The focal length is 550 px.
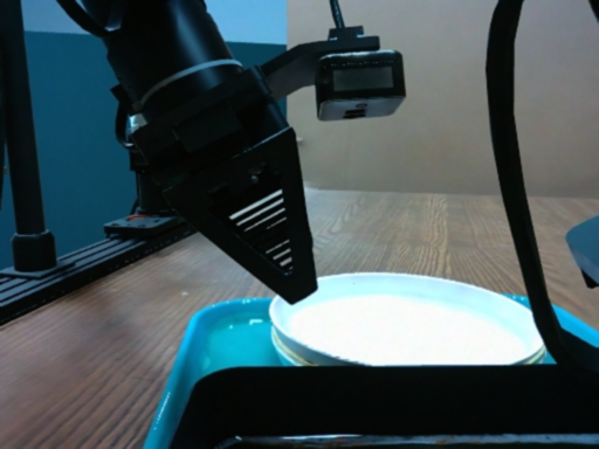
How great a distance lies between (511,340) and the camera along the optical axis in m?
0.385

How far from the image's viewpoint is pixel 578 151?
1.166 m

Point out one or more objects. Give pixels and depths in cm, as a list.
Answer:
- pale yellow plate (300, 359): 33.1 cm

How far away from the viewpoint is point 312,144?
1.289 m

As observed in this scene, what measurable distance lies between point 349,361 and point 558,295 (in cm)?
32.9

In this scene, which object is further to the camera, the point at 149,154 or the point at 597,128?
the point at 597,128

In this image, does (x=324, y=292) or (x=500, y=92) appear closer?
(x=500, y=92)

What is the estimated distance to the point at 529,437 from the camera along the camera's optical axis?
0.284 meters

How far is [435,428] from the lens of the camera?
0.286 m

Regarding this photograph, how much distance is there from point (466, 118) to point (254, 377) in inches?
40.92

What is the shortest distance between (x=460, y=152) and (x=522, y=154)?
129mm

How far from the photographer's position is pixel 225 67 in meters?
0.270

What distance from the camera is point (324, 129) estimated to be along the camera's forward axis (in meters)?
1.276

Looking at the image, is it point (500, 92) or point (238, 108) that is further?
point (238, 108)

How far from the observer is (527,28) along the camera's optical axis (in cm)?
113.6

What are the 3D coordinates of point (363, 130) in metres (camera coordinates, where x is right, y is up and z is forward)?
(0.145, 0.214, 1.255)

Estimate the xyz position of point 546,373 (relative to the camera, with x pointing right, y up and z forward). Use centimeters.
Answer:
(12.8, -7.7, 28.6)

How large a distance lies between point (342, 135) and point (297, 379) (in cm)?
103.0
